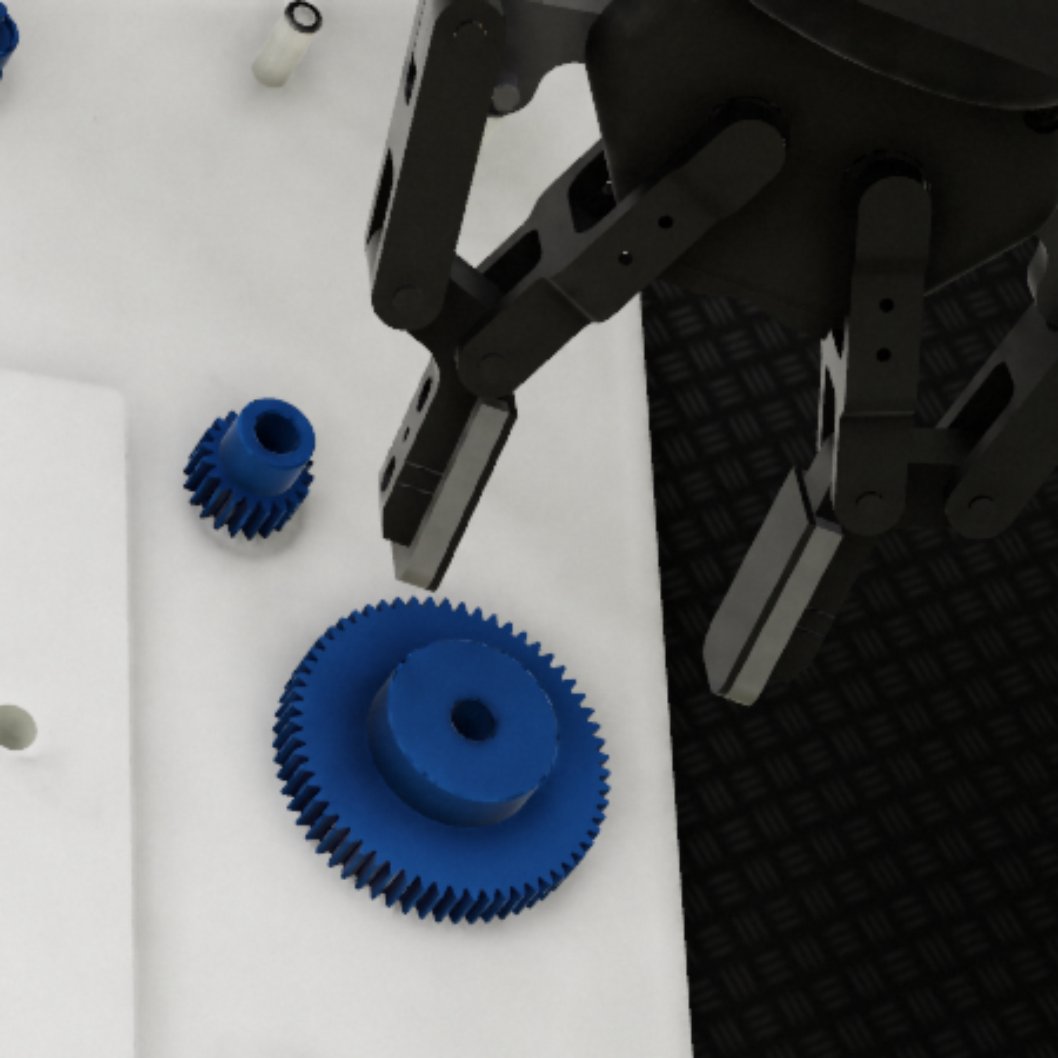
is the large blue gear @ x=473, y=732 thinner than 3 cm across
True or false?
false
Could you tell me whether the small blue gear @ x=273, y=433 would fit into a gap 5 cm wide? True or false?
true
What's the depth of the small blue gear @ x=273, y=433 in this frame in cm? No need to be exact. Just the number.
105
